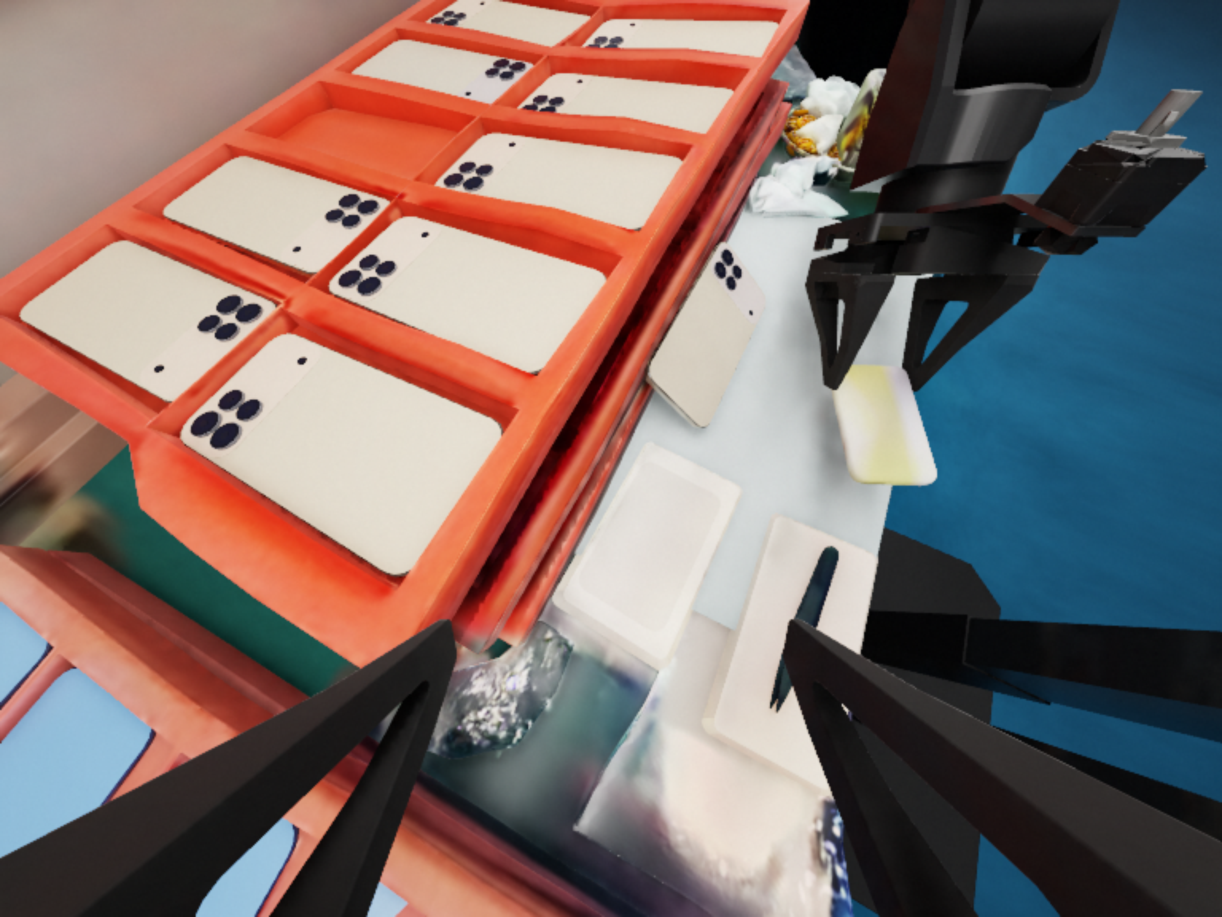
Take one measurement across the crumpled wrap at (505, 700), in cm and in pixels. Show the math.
Physical size: about 5.8 cm
Endpoints: (462, 668), (534, 721)
Size in the image = sqrt((534 - 462)^2 + (721 - 668)^2) = 89 px
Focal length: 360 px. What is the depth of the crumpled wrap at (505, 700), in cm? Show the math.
Distance = focal length * physical size / size in the image = 360 * 5.8 / 89 = 23.5 cm
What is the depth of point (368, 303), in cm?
21.1
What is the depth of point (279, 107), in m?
0.304
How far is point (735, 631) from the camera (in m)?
0.253
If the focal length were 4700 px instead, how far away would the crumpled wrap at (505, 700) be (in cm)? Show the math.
Distance = focal length * physical size / size in the image = 4700 * 5.8 / 89 = 306.3 cm
